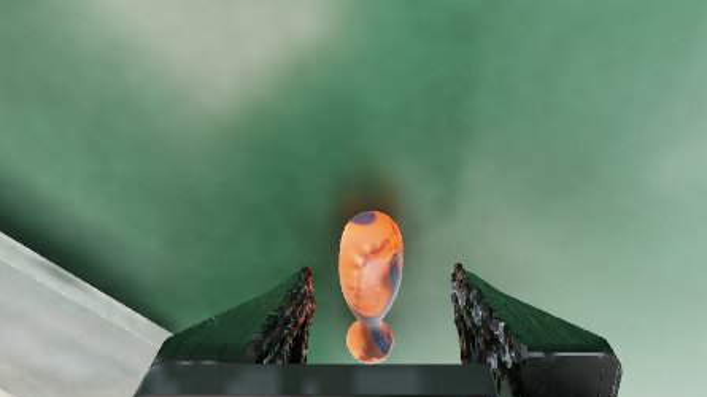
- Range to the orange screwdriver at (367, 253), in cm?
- about 17.2cm
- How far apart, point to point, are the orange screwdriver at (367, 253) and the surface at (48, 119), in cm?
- about 10.3cm
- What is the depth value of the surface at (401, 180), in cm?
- about 17.4cm
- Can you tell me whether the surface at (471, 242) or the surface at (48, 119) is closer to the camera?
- the surface at (48, 119)
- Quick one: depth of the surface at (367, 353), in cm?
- about 22.4cm
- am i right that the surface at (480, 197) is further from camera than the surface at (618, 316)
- no
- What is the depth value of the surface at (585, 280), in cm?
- about 21.5cm
